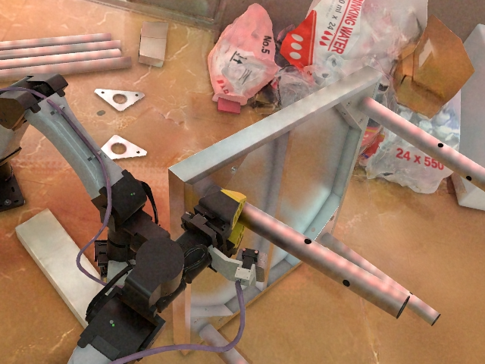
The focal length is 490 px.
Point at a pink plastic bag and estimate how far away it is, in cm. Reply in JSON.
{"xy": [239, 69], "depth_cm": 146.2}
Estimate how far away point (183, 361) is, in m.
1.035
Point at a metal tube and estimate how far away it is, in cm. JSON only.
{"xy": [17, 73], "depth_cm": 134.8}
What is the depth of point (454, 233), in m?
1.436
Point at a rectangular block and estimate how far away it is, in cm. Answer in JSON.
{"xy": [151, 44], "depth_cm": 153.8}
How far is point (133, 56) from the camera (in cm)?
154.2
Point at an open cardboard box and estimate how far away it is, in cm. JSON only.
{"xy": [426, 93], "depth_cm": 131.0}
